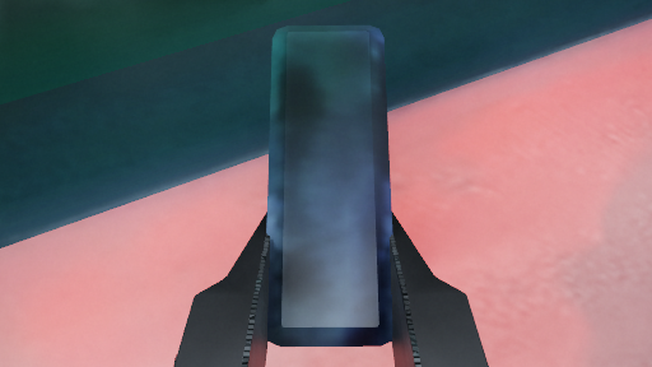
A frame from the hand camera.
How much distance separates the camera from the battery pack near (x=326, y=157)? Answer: roughly 10.4 cm
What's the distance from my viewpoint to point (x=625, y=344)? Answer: roughly 17.1 cm
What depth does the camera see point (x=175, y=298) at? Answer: roughly 17.6 cm
